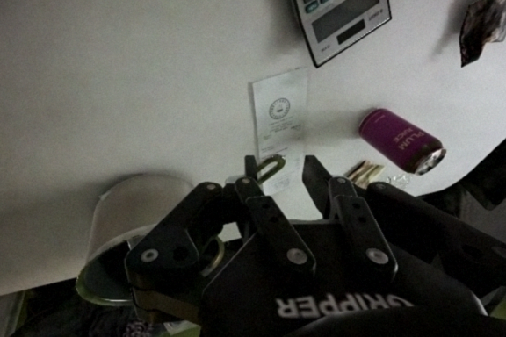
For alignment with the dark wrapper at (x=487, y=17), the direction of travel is right.
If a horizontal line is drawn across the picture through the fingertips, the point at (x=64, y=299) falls below it.
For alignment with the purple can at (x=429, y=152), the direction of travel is right.
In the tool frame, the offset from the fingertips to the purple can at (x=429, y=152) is 25.0 centimeters to the right, 5.3 centimeters down and 14.7 centimeters forward.
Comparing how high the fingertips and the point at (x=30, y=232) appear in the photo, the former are higher.
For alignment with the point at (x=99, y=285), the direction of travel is left.
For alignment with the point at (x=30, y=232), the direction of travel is left.
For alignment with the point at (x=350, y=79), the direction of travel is right.
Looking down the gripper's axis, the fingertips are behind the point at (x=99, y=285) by 5.4 centimeters.
